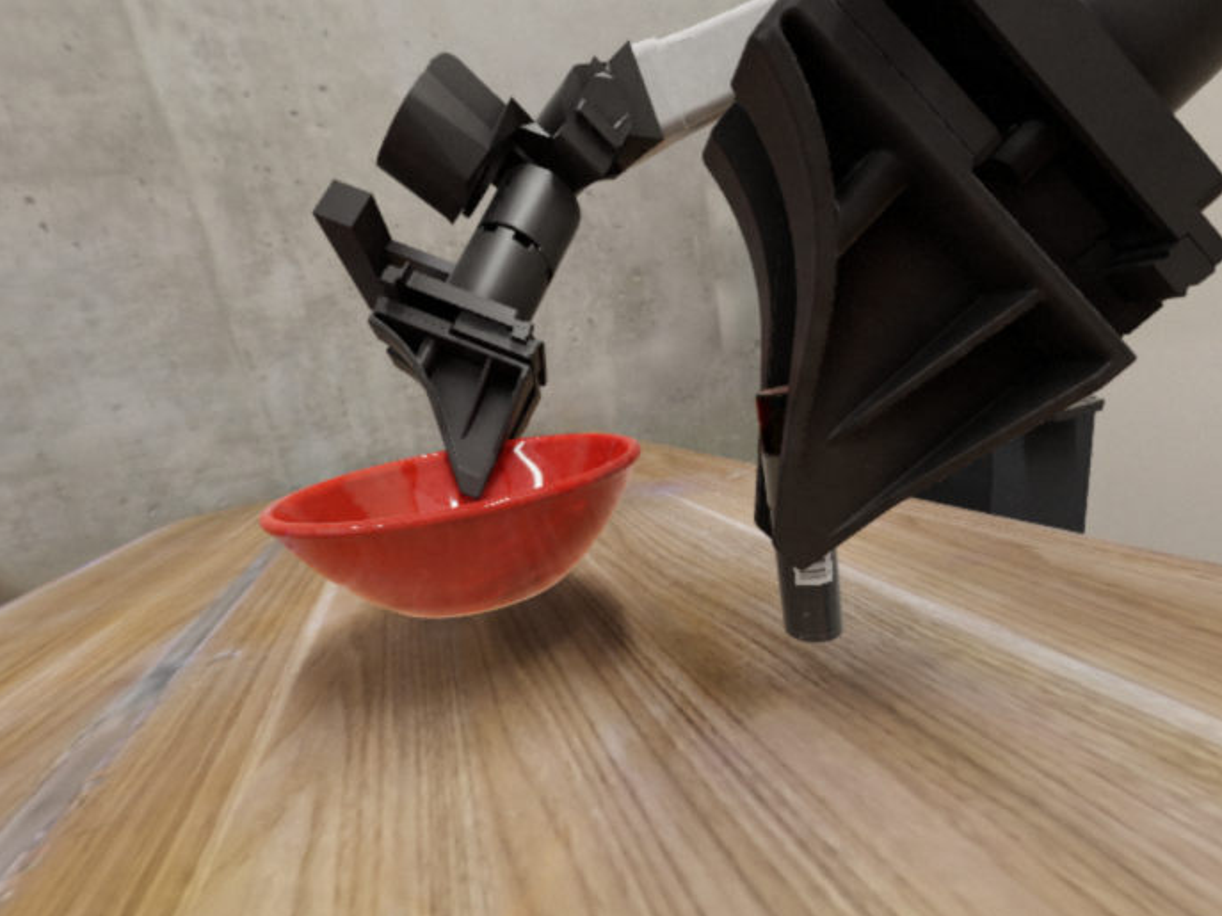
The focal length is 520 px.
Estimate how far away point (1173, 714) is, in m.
0.147
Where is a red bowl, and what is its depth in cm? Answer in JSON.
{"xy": [440, 543], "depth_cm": 16.3}
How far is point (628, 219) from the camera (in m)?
0.936
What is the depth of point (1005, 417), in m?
0.118
